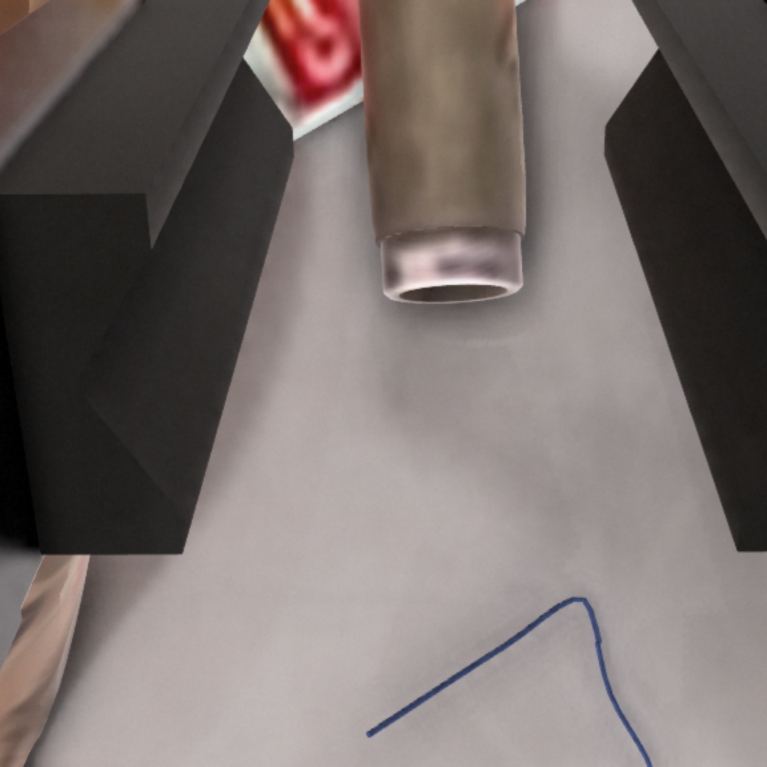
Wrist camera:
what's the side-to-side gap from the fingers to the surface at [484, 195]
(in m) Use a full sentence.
Laterally, the surface at [484, 195] lies away from the gripper tips by 0.004m to the right.

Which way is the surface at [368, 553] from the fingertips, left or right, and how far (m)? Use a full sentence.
The TCP must translate sideways to align with the surface at [368, 553], by 0.009m to the left.

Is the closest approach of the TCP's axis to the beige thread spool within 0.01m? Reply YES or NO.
NO

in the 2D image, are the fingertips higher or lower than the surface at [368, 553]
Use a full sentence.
The fingertips are higher in the 2D image.

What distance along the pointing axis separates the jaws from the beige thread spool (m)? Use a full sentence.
To be level with the beige thread spool, the gripper must still advance 0.013m.

